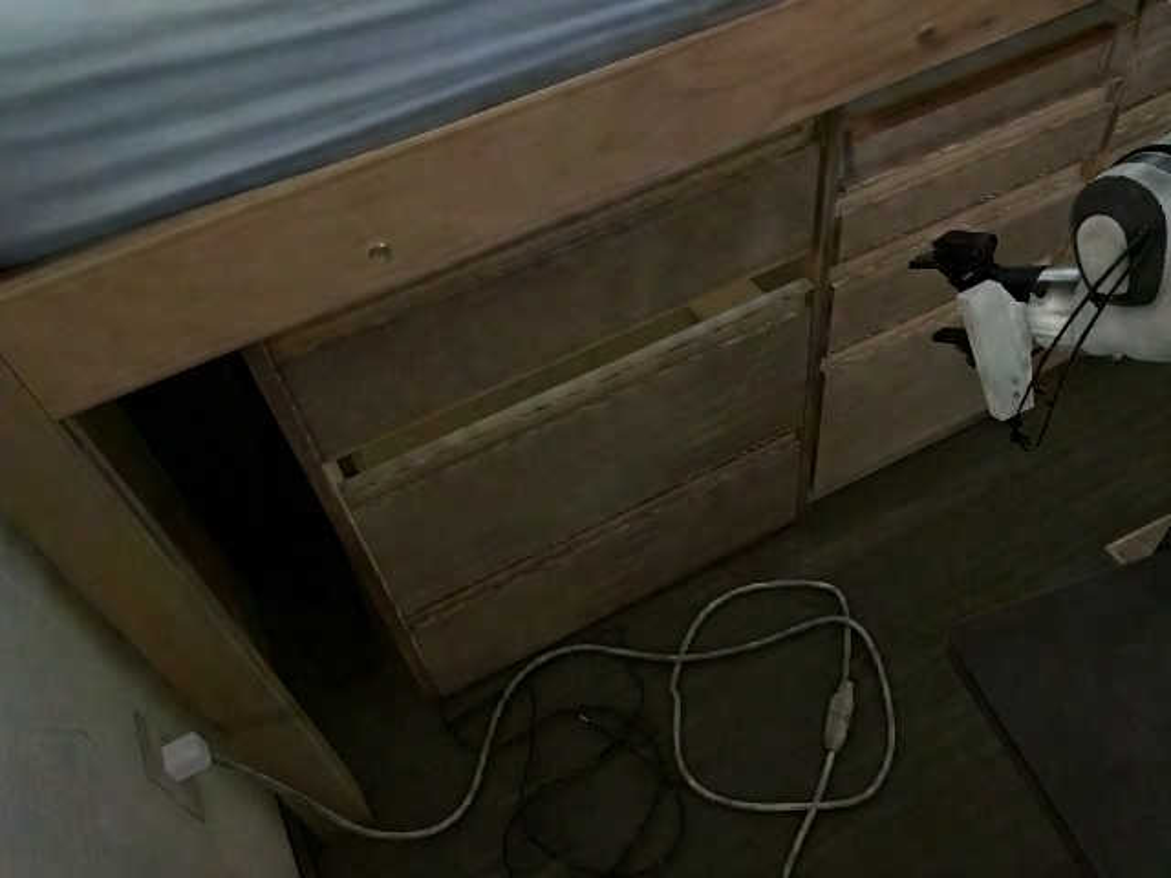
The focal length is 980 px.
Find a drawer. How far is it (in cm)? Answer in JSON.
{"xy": [465, 644], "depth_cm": 134.8}
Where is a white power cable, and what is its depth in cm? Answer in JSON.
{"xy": [837, 725], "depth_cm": 129.4}
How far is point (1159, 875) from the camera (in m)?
0.513
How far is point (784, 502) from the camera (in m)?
1.489
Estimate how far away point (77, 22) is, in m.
0.571
